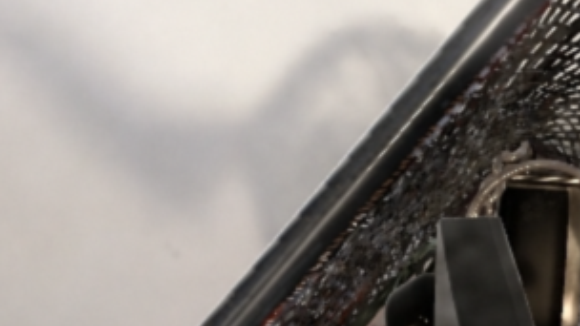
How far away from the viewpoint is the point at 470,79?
0.15 m

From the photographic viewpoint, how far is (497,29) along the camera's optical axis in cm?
15.5

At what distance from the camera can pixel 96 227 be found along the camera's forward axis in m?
0.26

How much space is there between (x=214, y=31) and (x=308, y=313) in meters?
0.10

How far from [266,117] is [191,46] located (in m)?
0.02

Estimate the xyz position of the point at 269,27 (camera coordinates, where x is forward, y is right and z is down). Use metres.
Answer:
(0.267, -0.004, -0.025)

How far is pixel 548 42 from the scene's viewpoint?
0.594ft

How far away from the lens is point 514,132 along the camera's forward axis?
237 mm

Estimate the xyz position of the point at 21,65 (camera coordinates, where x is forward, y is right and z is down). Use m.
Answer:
(0.267, -0.049, -0.018)

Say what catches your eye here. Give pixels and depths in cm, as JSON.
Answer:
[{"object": "gray pen holder", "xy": [434, 155], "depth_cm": 17.4}]

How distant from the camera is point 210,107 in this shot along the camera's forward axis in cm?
26.6

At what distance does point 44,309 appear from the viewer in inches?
10.35

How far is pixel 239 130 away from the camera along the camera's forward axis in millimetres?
265

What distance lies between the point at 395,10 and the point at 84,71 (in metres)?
0.06
